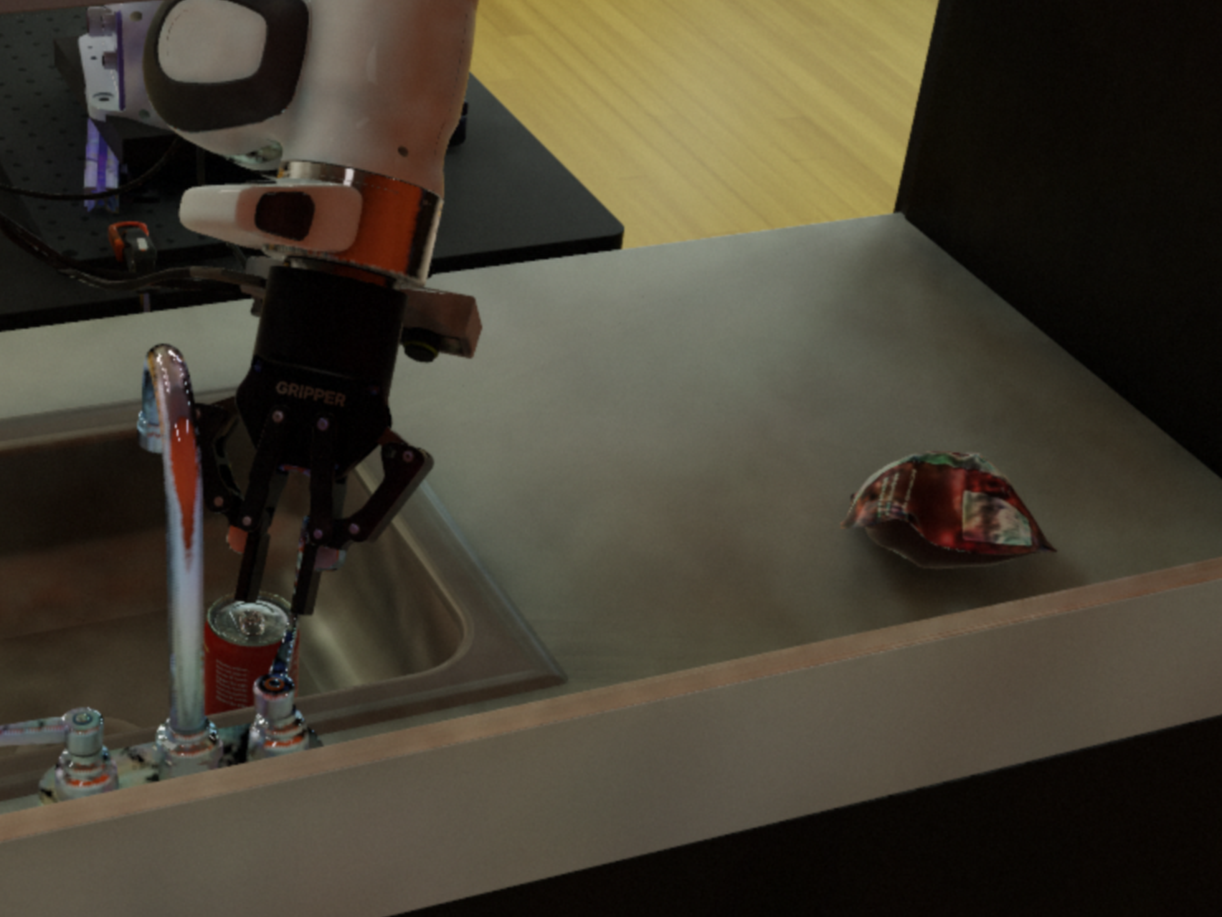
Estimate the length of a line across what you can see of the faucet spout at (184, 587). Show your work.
True size: about 19.3 cm
Opposite edges: (157, 345), (200, 726)
Size in the image = sqrt((200 - 157)^2 + (726 - 345)^2) = 383 px
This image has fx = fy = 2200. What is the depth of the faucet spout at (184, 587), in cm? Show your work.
Distance from the camera = focal length * true size / size in the image = 2200 * 19.3 / 383 = 110.9 cm
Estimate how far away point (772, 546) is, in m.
1.38
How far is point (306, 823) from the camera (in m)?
1.04
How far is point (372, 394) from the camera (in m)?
1.15
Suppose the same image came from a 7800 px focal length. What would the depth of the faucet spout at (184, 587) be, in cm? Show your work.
Distance from the camera = focal length * true size / size in the image = 7800 * 19.3 / 383 = 393.1 cm
